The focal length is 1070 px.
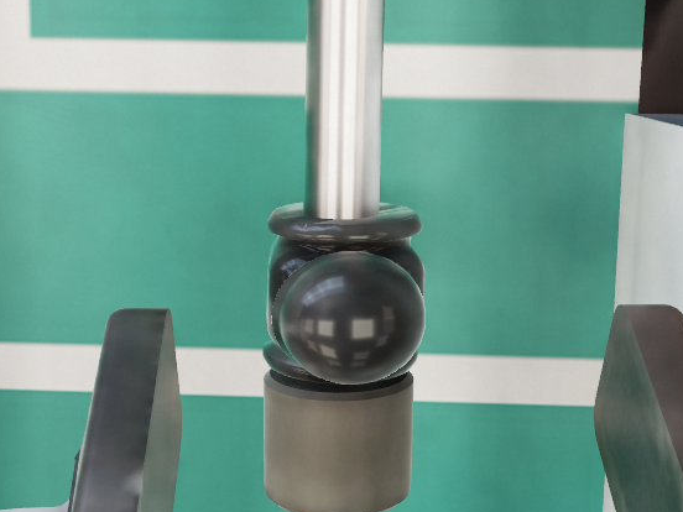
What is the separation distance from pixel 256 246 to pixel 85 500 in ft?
0.67

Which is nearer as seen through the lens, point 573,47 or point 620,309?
point 620,309

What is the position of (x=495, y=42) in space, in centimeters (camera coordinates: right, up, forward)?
(4.2, 5.8, 29.1)

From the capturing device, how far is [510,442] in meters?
0.31

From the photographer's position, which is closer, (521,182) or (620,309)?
(620,309)

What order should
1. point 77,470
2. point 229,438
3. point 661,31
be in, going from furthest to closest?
point 229,438, point 661,31, point 77,470

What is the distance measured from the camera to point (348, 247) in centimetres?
21.1

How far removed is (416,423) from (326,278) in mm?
127

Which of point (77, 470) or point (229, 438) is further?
point (229, 438)

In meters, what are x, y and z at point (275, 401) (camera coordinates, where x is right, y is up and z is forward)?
(-0.014, -0.030, 0.220)

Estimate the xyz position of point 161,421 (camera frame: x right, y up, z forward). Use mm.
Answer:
(-20, -18, 116)

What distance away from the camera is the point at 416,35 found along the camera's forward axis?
29.0cm

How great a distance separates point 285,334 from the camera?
199 mm

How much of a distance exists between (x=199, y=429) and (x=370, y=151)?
130 mm

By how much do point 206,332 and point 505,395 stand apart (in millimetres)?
88

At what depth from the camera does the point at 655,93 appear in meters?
0.29

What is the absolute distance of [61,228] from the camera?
0.990 ft

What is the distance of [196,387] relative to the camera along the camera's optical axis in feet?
1.02

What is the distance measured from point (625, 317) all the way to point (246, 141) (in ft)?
0.62

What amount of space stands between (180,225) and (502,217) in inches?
3.58

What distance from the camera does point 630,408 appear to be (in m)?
0.12

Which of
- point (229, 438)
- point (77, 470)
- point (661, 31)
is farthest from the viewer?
point (229, 438)

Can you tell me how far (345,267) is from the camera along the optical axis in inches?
7.74
